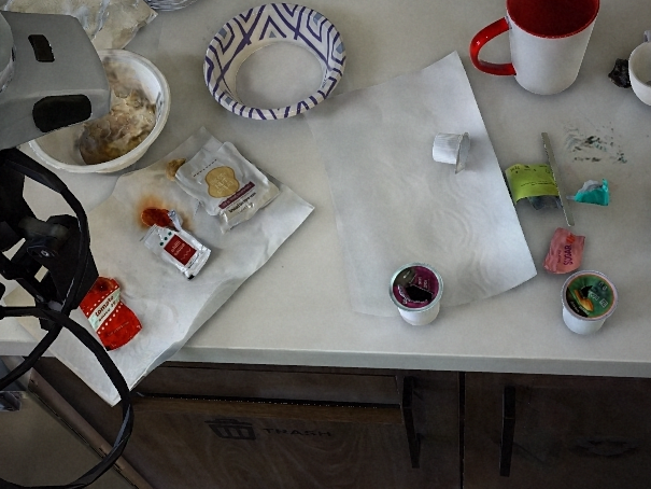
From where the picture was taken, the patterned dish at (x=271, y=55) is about 1.153 m away.
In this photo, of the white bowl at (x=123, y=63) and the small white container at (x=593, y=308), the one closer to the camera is the small white container.
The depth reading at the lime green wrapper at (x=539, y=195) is 0.998 m.
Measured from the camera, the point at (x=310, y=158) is 1.085 m away.
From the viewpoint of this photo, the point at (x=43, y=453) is 1.395 m away.
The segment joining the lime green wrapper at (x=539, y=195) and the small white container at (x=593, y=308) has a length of 0.133 m.
